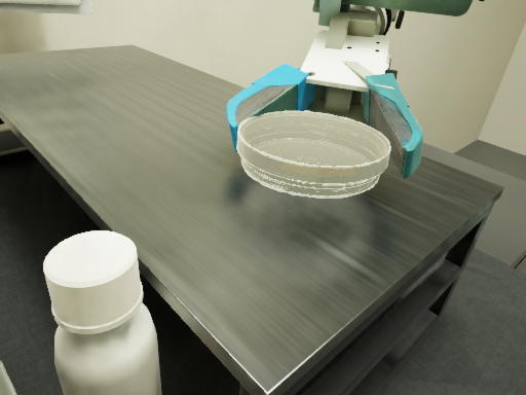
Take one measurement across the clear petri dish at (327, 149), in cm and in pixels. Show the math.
True span ~ 9.4 cm
Edge pixels: (237, 135), (388, 160)
Apparent span = sqrt((388 - 237)**2 + (160 - 135)**2) = 153 px
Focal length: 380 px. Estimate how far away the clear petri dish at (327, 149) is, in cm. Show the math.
Depth = focal length * true span / apparent span = 380 * 9.4 / 153 = 23.3 cm
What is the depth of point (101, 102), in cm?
39.0
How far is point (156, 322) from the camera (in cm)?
34.5
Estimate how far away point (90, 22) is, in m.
0.71
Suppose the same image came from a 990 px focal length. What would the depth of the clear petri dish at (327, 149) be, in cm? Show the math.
Depth = focal length * true span / apparent span = 990 * 9.4 / 153 = 60.8 cm
